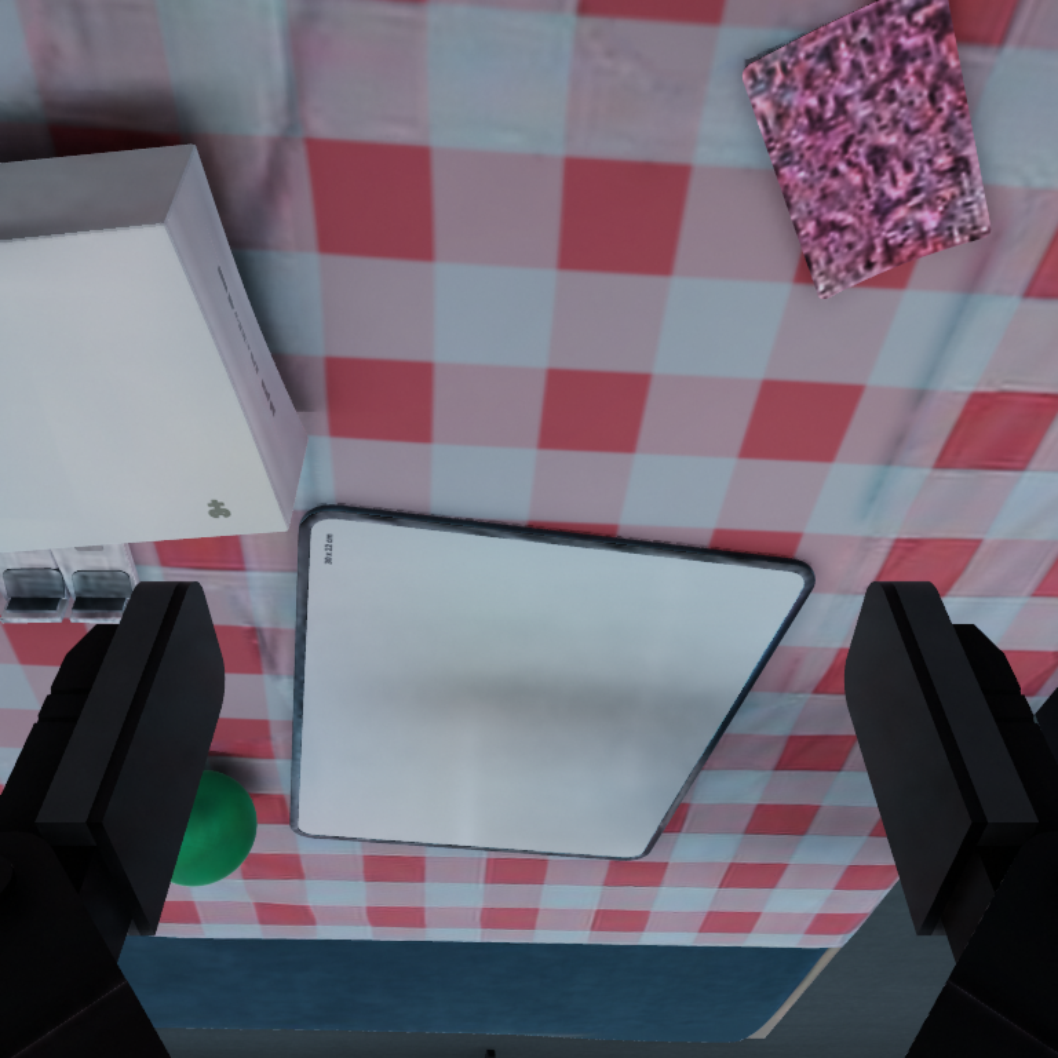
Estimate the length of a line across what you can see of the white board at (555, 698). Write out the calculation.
True size ≈ 23.0 cm
Edge pixels: (295, 668), (732, 719)
Size in pixels = √((732 - 295)² + (719 - 668)²) = 440 px
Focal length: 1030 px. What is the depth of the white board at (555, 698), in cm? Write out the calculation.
Distance from the camera = focal length × true size / size in pixels = 1030 × 23.0 / 440 = 53.8 cm
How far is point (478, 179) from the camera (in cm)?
32.1
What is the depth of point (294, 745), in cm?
56.2
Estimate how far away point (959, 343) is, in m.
0.370
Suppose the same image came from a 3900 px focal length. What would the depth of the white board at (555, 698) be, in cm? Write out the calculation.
Distance from the camera = focal length × true size / size in pixels = 3900 × 23.0 / 440 = 203.9 cm
